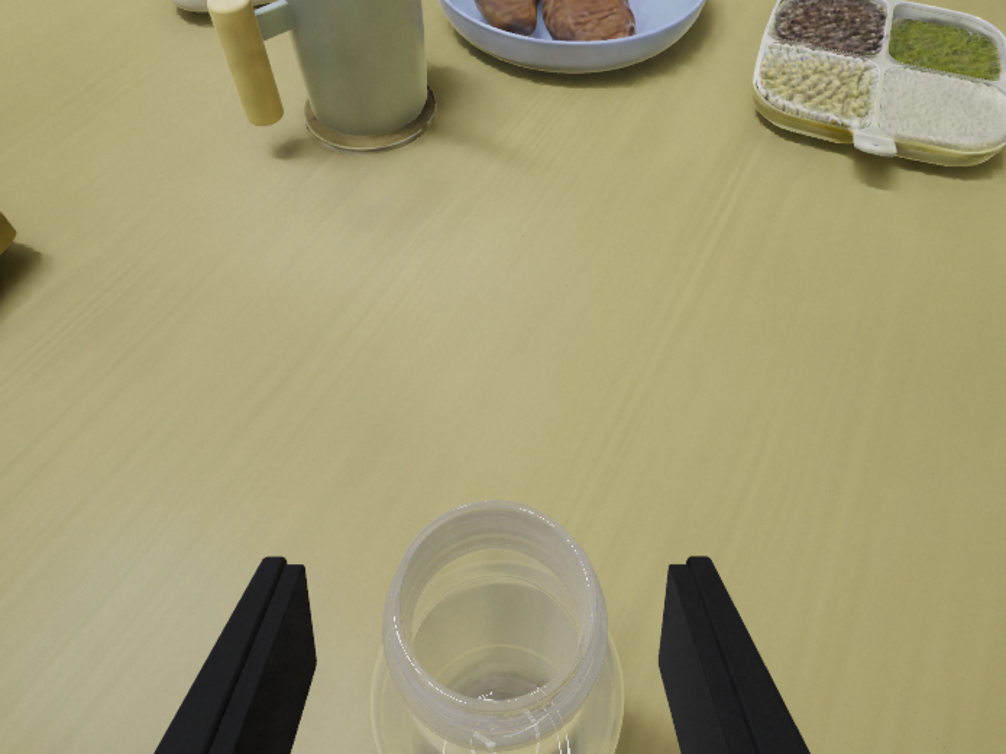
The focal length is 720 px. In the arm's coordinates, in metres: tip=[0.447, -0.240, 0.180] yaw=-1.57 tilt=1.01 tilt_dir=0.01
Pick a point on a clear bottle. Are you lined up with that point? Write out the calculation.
Clear bottle: at (517, 680)
Where the gripper would land, going straight down: (495, 731)
Offset right in the image ~ 0.007 m
Offset up in the image ~ 0.016 m
Image right, in the arm's axes = (cos(yaw), sin(yaw)) = (cos(-1.57), sin(-1.57)) = (0.001, -1.000)
Image up, in the arm's axes = (-sin(yaw), cos(yaw)) = (1.000, 0.001)
Move = offset right * image right + offset up * image up = 0.007 * (0.001, -1.000) + 0.016 * (1.000, 0.001) = (0.016, -0.007) m
New position = tip + move = (0.447, -0.240) + (0.016, -0.007) = (0.463, -0.247) m
Distance to move = sqrt(0.016**2 + (-0.007)**2) = 0.017 m
Lined up (within 0.02 m)? 0.017 < 0.02, so yes
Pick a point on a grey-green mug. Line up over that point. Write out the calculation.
Grey-green mug: at (345, 22)
Where the gripper would land, going straight down: (495, 731)
Offset right in the image ~ -0.086 m
Offset up in the image ~ 0.346 m
Image right, in the arm's axes = (cos(yaw), sin(yaw)) = (cos(-1.57), sin(-1.57)) = (0.001, -1.000)
Image up, in the arm's axes = (-sin(yaw), cos(yaw)) = (1.000, 0.001)
Move = offset right * image right + offset up * image up = -0.086 * (0.001, -1.000) + 0.346 * (1.000, 0.001) = (0.346, 0.086) m
New position = tip + move = (0.447, -0.240) + (0.346, 0.086) = (0.793, -0.154) m
Distance to move = sqrt(0.346**2 + 0.086**2) = 0.357 m
Lined up already (within 0.02 m)? 0.357 >= 0.02, so no
